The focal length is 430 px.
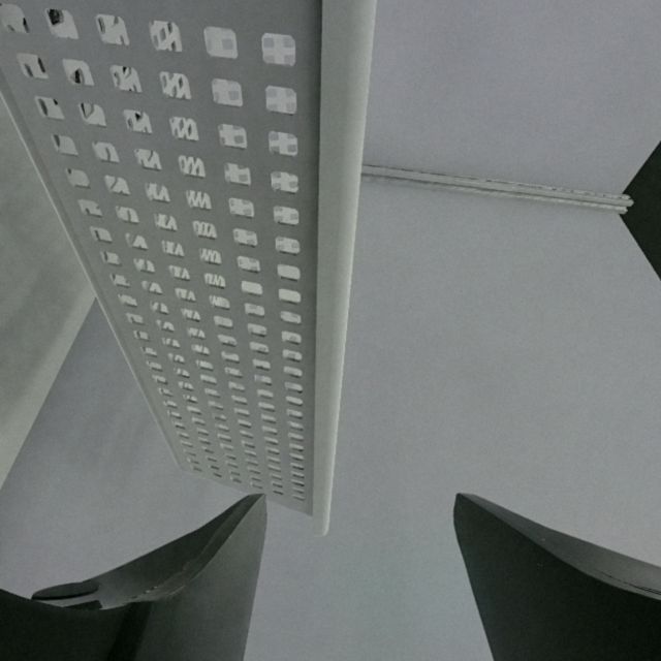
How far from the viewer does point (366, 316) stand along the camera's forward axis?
2.091ft

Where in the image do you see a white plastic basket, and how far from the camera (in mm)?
(327, 91), 91 mm

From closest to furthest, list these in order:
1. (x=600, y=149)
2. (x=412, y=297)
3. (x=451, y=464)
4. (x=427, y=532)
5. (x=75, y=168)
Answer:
(x=75, y=168), (x=427, y=532), (x=451, y=464), (x=412, y=297), (x=600, y=149)

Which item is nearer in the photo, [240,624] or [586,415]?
[240,624]

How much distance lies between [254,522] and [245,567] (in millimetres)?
12

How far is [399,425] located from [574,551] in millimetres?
466

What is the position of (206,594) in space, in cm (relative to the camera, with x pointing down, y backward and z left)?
(4.3, -7.1, 2.0)

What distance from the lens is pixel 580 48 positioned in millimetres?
696

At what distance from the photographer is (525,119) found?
0.785 meters

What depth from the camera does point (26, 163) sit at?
0.420 metres

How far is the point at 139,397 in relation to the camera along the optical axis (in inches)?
20.18

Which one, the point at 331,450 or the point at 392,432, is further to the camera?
the point at 392,432

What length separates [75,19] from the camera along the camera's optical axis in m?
0.104

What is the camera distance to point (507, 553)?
0.302 ft

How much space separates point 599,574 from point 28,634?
7.1 cm

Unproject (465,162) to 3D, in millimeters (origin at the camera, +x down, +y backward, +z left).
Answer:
(-330, -851, -265)

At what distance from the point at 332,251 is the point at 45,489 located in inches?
18.31

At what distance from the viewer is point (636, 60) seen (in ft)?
2.324
